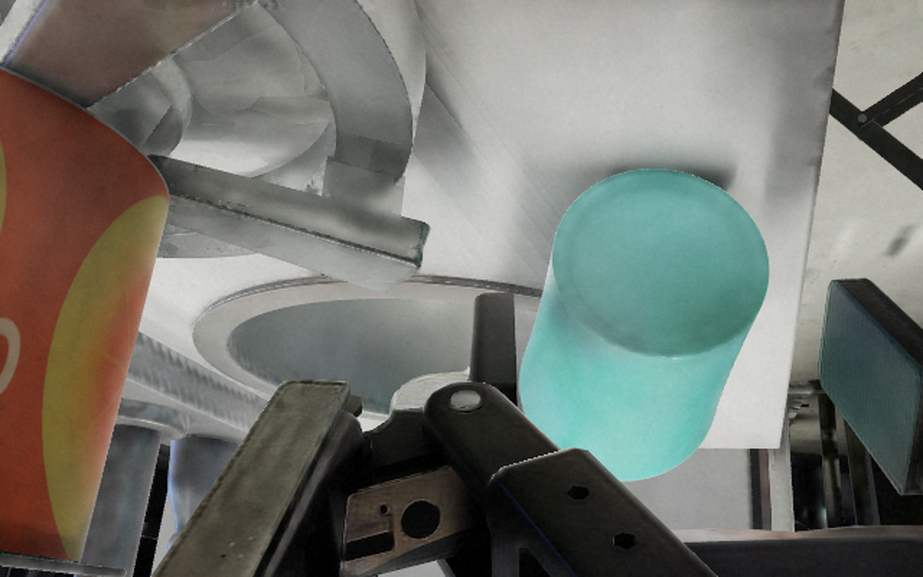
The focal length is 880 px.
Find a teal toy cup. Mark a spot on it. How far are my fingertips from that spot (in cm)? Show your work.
Where the fingertips would meet: at (661, 322), depth ≈ 17.0 cm
Teal toy cup: at (651, 367), depth ≈ 15.4 cm
Ahead = object depth - fingertip depth = 15.4 - 17.0 = -1.6 cm
Right of the fingertips ≈ -0.5 cm
Down from the fingertips ≈ 0.7 cm
Straight-line distance = √(ahead² + right² + down²) = √((-1.6)² + (-0.5)² + 0.7²) = 1.8 cm
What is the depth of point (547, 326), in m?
0.175
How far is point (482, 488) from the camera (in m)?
0.105
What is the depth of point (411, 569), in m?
0.406
